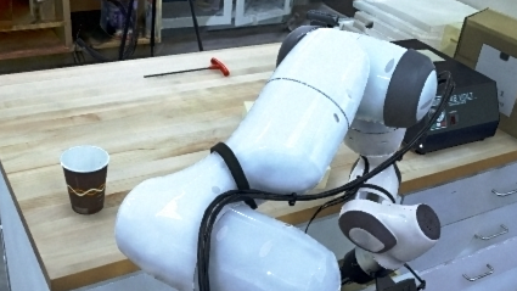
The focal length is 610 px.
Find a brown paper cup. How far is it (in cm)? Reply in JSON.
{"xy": [85, 199], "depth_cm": 112.1}
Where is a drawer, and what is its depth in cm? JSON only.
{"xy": [488, 230], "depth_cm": 169.7}
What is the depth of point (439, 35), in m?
1.897
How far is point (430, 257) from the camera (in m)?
1.608
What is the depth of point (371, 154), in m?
0.960
